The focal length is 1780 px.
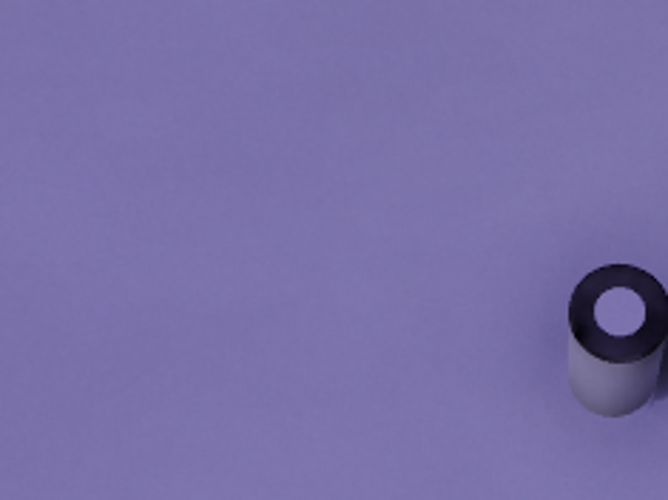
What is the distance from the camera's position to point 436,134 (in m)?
0.16

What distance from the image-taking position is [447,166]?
157 mm

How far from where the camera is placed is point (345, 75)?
0.527 feet

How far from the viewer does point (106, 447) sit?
152 mm

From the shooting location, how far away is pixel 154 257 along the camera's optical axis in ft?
0.52

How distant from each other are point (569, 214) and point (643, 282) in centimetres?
2.3

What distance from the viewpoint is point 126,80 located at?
0.534ft

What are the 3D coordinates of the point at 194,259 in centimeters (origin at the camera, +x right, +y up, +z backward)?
(-1.2, -0.1, -15.7)

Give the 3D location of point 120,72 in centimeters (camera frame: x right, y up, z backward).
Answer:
(-1.9, 1.6, -16.3)

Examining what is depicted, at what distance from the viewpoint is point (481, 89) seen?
159 mm

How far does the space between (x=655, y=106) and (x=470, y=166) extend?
17mm

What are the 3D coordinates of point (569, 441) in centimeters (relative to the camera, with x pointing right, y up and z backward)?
(2.0, -1.6, -14.8)

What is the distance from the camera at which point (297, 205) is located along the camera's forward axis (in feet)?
0.52

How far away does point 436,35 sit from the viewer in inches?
6.33
